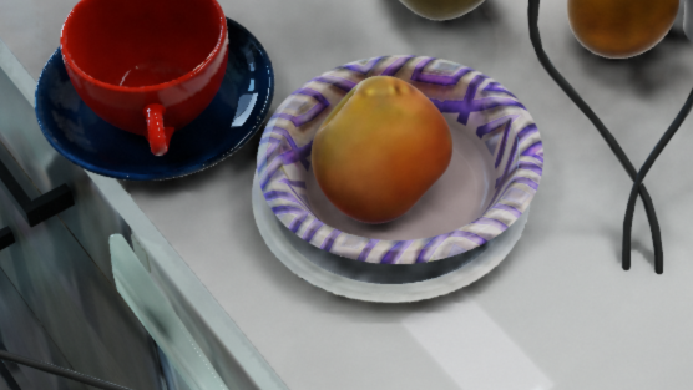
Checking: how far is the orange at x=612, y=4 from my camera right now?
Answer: 33.1 inches
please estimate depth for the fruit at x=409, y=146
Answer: 30.0 inches
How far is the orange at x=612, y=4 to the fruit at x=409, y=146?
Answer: 6.5 inches
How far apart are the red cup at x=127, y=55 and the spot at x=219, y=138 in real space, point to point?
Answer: 3.0 inches
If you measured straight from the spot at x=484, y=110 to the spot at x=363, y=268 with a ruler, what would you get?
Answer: 4.5 inches
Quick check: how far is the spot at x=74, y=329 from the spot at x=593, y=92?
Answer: 21.9 inches
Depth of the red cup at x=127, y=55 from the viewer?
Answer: 33.7 inches
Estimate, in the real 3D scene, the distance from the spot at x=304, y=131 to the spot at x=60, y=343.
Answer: 23.4 inches
